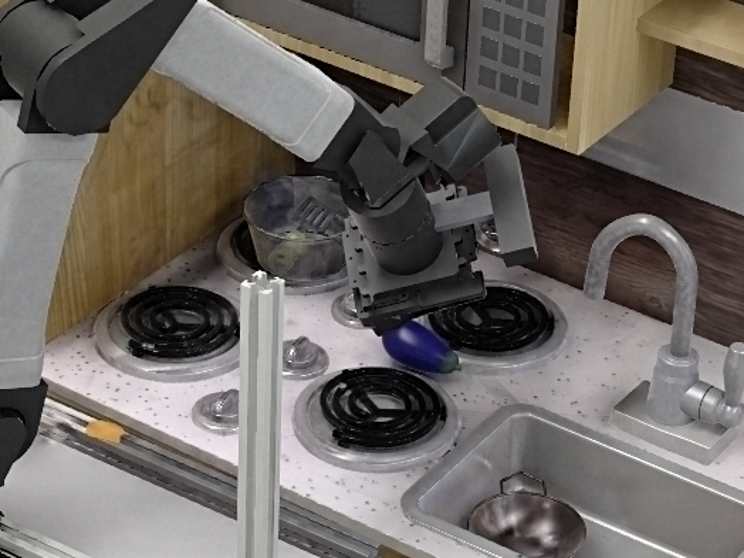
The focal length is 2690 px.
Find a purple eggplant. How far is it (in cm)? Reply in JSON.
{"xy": [423, 357], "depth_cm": 219.7}
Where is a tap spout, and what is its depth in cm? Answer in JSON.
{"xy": [622, 229], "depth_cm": 209.6}
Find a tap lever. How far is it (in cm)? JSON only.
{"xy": [736, 376], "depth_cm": 210.4}
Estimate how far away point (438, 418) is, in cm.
213.5
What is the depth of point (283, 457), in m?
2.105
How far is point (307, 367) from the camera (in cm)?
220.3
